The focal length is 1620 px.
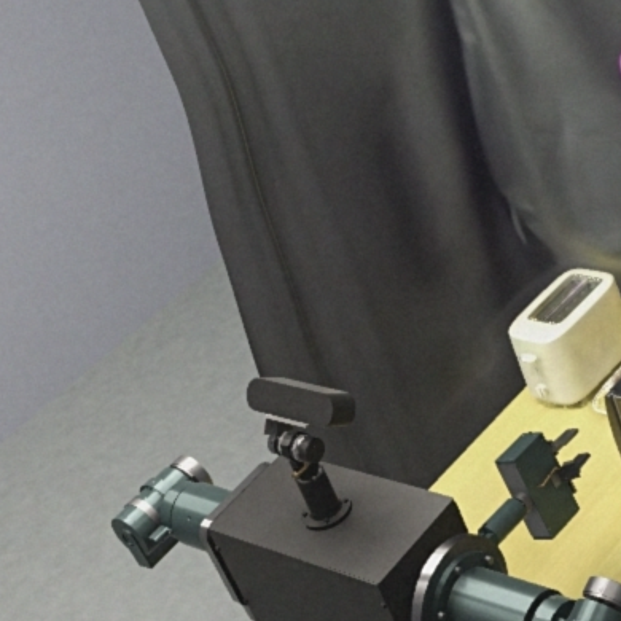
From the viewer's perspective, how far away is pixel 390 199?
3282 millimetres

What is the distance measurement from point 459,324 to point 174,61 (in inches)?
34.76

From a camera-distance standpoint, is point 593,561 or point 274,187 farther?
point 274,187

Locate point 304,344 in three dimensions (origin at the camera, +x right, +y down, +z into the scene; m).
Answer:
(-0.011, 0.070, 3.307)

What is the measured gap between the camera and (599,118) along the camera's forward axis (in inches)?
124.05

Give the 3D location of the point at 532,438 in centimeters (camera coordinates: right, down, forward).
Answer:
(35.3, 20.4, 256.5)

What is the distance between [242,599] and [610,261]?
4.281 ft

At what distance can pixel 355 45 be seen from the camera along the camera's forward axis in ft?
10.463

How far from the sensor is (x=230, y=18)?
9.977 feet

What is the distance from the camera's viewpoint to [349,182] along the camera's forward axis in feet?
10.641

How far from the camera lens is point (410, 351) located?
3.420 metres

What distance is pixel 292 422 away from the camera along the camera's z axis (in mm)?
2003

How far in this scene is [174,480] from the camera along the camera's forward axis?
7.845ft

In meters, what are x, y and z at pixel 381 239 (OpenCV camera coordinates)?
(0.144, -0.144, 3.287)

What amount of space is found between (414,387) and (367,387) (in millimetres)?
131

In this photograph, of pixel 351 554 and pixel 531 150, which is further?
pixel 531 150

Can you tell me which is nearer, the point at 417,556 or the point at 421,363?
the point at 417,556

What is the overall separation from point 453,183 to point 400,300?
264 millimetres

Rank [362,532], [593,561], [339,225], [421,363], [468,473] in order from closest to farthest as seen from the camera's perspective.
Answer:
[362,532]
[593,561]
[468,473]
[339,225]
[421,363]

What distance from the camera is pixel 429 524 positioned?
78.46 inches

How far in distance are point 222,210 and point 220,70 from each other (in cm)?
28.3

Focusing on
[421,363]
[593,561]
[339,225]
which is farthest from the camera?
[421,363]

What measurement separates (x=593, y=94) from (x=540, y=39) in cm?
15.0
